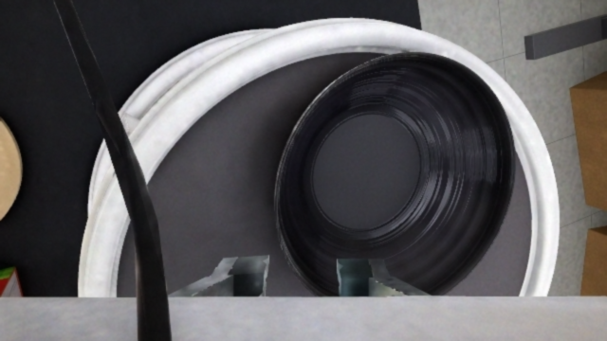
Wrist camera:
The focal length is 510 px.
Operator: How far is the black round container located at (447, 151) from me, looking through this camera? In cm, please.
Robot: 30.3 cm
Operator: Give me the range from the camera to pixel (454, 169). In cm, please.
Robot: 30.4 cm
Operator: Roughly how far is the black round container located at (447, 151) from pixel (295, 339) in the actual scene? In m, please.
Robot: 0.211 m
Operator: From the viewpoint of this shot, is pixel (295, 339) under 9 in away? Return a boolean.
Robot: True
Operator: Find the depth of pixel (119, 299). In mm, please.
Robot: 138 mm
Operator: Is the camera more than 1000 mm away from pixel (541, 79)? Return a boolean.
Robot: True
